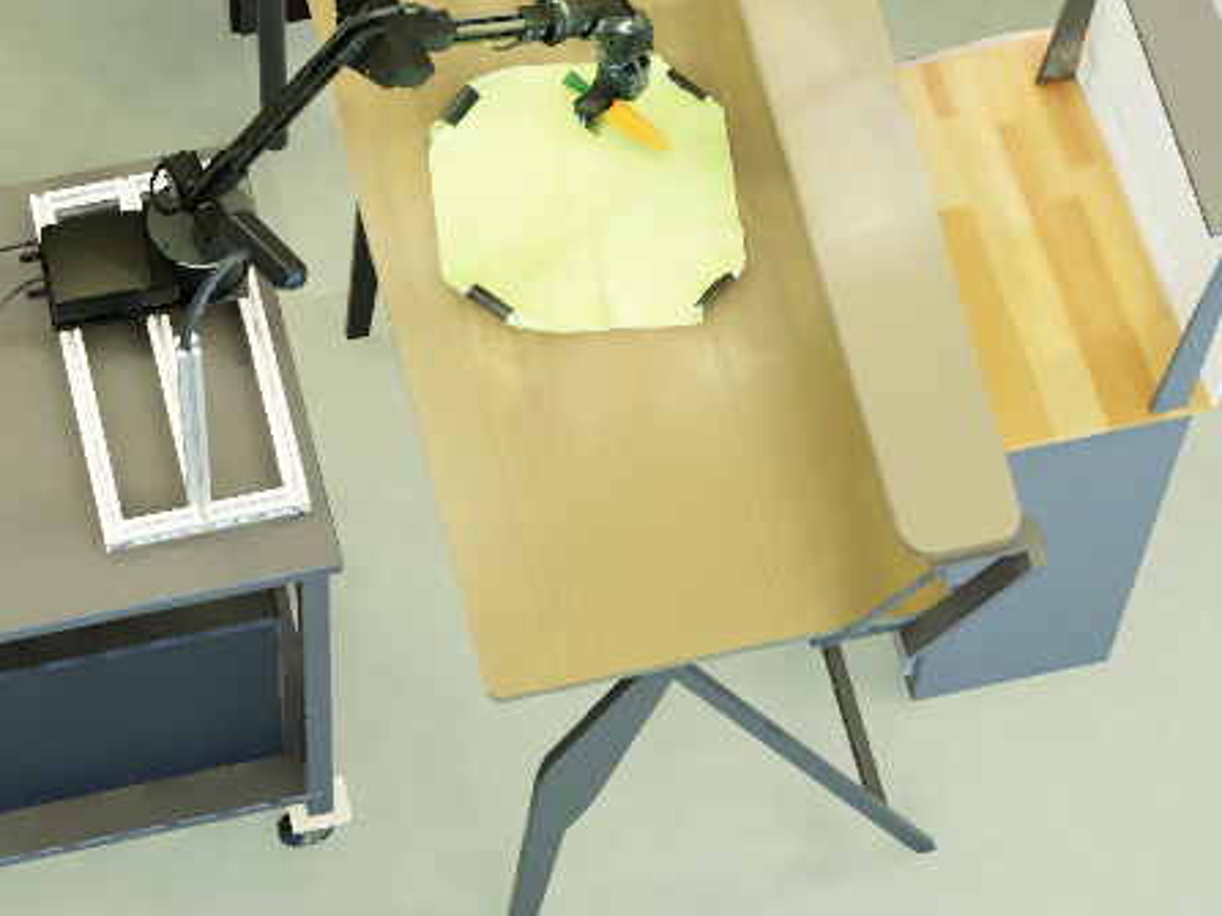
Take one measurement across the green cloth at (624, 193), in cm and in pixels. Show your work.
Physical size: about 29.2 cm
Edges: (435, 209), (734, 185)
Apparent size = sqrt((734 - 435)^2 + (209 - 185)^2) = 300 px
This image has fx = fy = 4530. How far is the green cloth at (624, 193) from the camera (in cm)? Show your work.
Depth = focal length * physical size / apparent size = 4530 * 29.2 / 300 = 440.9 cm
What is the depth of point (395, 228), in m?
4.365
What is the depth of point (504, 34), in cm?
419.5
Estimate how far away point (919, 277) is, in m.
4.209
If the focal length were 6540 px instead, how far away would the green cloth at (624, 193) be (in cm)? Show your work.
Depth = focal length * physical size / apparent size = 6540 * 29.2 / 300 = 636.6 cm
